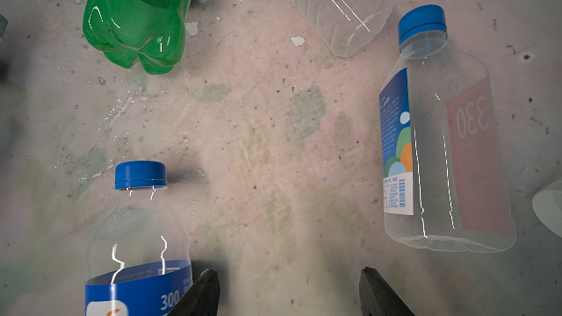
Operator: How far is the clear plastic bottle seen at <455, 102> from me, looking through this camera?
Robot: 14.0 centimetres.
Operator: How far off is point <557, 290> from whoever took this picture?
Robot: 17.1 centimetres.
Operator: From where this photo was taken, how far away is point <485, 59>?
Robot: 20.1 centimetres.
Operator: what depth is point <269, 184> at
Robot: 19.0 centimetres.
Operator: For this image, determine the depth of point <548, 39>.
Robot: 20.1 centimetres.
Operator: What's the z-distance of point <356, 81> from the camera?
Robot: 20.2 centimetres.
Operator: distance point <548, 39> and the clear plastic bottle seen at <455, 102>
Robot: 14.9 centimetres.
